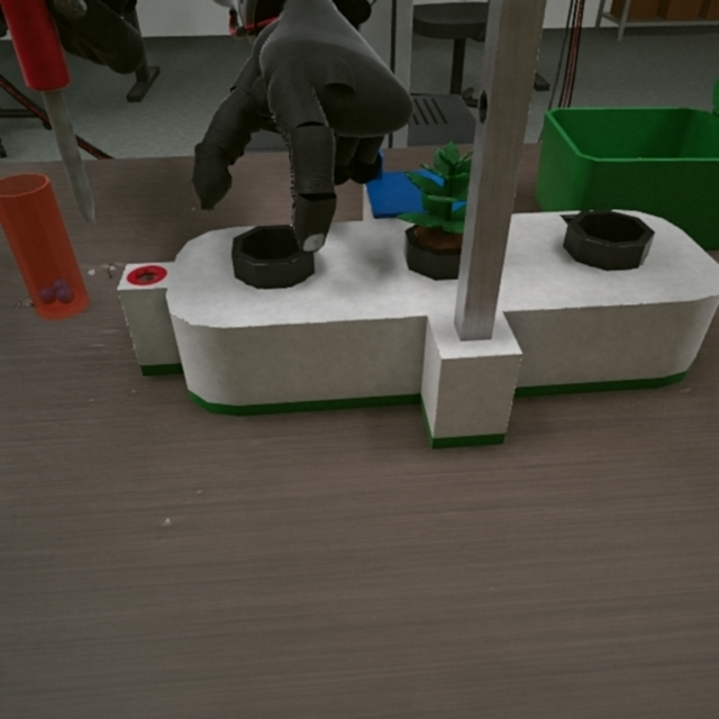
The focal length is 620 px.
Operator: Which of these two is further from the camera: the red handle at column 39, row 57, the octagonal black holder at column 615, row 229?
Robot: the octagonal black holder
Operator: how much further back is the surface at column 607, row 172 compared to the surface at column 106, row 44
Use cm.
Robot: 17.1 cm
Operator: How much is the distance from the red handle at column 39, row 57 to the surface at column 106, row 44 (cm)?
Robot: 3.0 cm
Operator: For this image, determine the depth of the potted plant at column 429, row 239. Use cm.
Robot: 35.2 cm
Operator: Is the surface at column 264, row 312 nearer to the camera than the vial at column 52, row 247, or the other way round?
Robot: the surface at column 264, row 312
Operator: How far from the camera would you say the surface at column 321, row 384 is (cm)?
Robot: 34.7 cm
Operator: The surface at column 397, row 708 is how far from the camera (cm)?
Robot: 23.4 cm
